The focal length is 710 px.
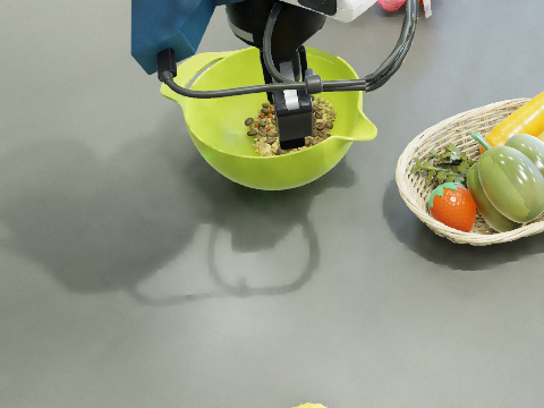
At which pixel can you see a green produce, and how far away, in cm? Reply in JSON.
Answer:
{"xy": [498, 193], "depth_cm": 64.0}

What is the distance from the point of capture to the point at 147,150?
839 mm

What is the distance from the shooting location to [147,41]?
0.45m

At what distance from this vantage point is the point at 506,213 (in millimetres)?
645

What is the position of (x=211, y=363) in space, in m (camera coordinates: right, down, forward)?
(-0.055, 0.144, 0.640)

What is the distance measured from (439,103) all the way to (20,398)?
0.55 meters

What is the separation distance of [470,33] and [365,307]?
1.447 ft

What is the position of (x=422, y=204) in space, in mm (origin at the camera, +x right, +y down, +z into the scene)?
(149, 1, 703)

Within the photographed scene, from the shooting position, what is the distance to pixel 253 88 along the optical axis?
42.9 centimetres

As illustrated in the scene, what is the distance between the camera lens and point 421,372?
24.03 inches

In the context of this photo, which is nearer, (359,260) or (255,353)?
(255,353)

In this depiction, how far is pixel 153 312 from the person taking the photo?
684 mm

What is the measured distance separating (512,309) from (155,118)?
476mm

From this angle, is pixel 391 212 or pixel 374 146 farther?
pixel 374 146

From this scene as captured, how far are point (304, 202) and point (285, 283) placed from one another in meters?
0.11

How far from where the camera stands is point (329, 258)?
0.70 m

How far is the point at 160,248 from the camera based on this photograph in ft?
2.42

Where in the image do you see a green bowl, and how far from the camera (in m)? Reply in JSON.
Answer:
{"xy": [241, 163], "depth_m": 0.682}

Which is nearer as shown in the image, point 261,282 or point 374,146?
point 261,282
